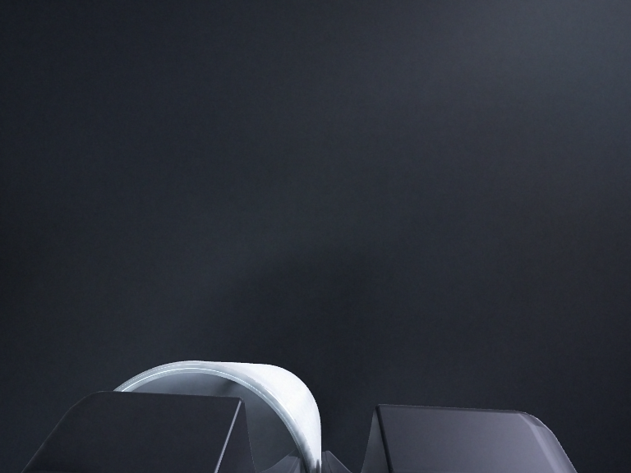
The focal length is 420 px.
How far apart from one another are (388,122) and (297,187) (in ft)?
0.255

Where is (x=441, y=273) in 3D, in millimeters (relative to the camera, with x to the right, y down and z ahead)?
(80, 23, 267)

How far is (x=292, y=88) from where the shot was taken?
0.995 feet

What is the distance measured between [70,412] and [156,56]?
323 millimetres

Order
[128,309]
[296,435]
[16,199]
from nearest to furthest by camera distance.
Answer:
[296,435] < [128,309] < [16,199]

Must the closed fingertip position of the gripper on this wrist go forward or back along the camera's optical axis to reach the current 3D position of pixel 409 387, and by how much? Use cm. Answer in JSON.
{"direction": "forward", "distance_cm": 10.3}

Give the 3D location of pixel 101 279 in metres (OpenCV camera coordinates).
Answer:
(-0.141, 0.028, 0.278)

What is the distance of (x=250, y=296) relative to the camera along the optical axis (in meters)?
0.270

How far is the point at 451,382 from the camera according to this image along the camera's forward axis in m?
0.251

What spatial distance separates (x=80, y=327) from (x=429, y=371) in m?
0.221

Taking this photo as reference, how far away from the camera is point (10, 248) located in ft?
0.940

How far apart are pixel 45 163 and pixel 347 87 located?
0.725 ft

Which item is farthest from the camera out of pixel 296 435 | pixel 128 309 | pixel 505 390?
pixel 128 309

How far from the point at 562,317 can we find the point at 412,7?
239 millimetres

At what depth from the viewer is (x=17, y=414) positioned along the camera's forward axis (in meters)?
0.261

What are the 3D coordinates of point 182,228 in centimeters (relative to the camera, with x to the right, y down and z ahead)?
(-8.9, -0.5, 28.3)

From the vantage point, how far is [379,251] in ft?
0.893

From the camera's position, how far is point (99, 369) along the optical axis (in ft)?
0.867

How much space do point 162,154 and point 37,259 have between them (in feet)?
0.355

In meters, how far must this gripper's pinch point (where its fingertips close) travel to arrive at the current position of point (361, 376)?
0.110

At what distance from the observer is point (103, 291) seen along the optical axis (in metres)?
0.276

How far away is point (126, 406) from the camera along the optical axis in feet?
0.156

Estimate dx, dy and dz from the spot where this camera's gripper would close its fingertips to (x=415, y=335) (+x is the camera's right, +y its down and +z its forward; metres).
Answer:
(0.063, -0.018, 0.110)

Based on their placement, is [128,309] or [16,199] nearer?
[128,309]

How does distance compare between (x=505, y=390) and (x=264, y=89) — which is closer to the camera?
(x=505, y=390)

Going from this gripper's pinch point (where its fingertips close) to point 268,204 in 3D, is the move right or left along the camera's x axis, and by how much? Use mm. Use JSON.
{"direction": "left", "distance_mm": 30}

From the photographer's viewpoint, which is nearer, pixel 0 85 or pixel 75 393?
pixel 75 393
